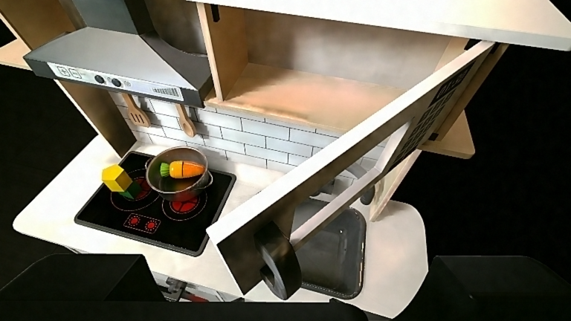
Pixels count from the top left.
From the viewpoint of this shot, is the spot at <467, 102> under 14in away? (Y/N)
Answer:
Y
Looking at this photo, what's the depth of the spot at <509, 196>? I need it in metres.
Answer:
1.235m
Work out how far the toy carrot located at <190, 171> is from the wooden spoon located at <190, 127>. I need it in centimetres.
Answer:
10.0cm
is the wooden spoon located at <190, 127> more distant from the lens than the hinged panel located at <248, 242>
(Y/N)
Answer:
Y
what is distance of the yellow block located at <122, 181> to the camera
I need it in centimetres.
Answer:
50.8cm
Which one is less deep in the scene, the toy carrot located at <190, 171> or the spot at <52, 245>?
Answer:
the toy carrot located at <190, 171>
